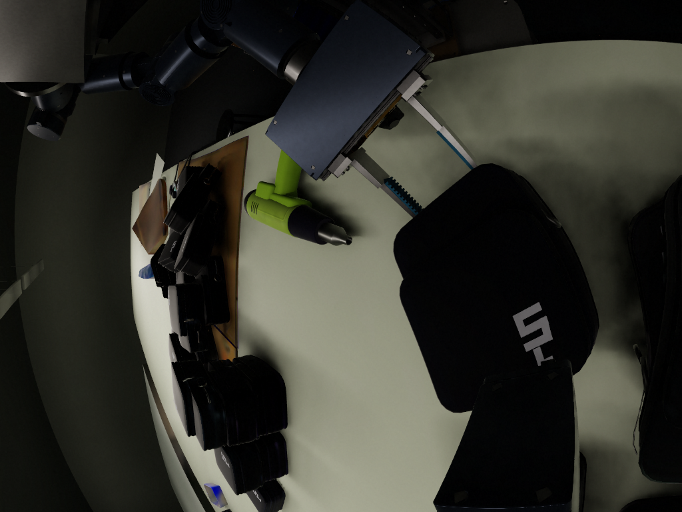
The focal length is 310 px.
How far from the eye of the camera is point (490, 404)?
105 mm

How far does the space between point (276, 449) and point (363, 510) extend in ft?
0.780

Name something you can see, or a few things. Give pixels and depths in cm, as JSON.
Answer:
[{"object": "black case", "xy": [457, 265], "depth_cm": 21.7}]

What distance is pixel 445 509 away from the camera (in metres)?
0.067

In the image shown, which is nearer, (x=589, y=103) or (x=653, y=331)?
(x=653, y=331)

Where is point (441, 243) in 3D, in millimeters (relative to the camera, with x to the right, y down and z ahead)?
(84, -11, 249)

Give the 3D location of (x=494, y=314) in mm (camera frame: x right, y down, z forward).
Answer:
(106, 40, 192)

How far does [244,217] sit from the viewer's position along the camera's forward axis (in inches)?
26.91

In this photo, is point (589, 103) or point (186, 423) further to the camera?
point (186, 423)

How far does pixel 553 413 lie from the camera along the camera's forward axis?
0.080 meters

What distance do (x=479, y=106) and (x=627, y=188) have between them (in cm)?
17.1

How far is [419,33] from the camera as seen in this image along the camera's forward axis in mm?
612

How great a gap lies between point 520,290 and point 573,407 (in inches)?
4.40

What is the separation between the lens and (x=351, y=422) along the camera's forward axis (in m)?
0.434

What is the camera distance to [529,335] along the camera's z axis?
171mm

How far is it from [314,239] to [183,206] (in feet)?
1.458

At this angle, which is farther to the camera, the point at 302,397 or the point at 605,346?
the point at 302,397

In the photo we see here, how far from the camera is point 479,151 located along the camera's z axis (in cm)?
28.2
